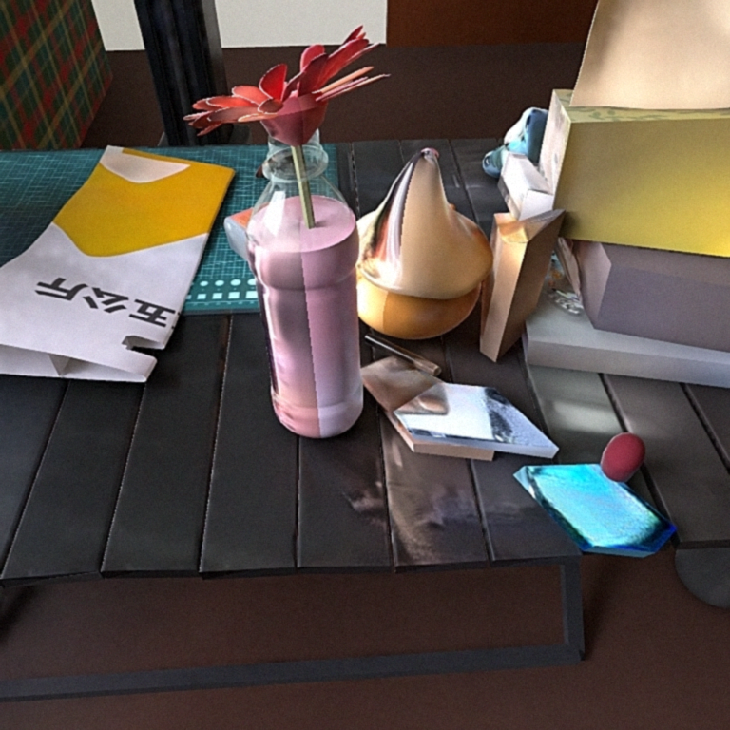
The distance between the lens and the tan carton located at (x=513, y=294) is 0.446 meters.
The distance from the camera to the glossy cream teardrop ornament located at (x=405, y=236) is 0.442 meters.
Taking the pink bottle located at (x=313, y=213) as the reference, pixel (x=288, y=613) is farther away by 0.506 meters.
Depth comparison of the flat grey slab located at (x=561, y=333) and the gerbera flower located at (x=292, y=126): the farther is the flat grey slab.
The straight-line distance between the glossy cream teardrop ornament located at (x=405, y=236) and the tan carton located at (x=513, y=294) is 0.087 meters.
